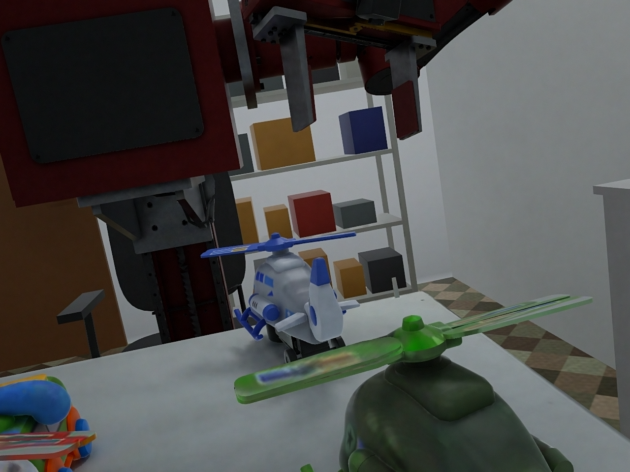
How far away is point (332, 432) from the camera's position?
365 millimetres

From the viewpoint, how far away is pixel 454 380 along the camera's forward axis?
0.215m

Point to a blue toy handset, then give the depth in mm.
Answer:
[45, 408], 318 mm

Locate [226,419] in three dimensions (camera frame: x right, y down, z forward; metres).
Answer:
(-0.068, 0.142, 0.410)

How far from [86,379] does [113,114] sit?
1.132ft

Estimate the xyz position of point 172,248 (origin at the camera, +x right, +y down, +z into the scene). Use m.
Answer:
(-0.276, 0.024, 1.023)

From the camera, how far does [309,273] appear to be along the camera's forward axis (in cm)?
49.7

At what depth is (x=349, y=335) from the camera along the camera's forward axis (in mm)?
539

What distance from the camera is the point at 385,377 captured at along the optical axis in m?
0.239

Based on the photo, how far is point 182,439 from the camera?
0.391 m

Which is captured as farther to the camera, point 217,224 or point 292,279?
point 217,224

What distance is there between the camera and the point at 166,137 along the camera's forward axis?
0.707m

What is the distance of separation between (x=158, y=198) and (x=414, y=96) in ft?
2.070

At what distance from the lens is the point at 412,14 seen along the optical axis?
422 millimetres

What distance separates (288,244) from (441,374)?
30.6cm

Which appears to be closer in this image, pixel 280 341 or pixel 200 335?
pixel 280 341

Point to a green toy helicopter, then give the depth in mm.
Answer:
(428, 417), 208 mm

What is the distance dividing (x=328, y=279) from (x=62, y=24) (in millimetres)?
518

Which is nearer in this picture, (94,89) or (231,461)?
(231,461)
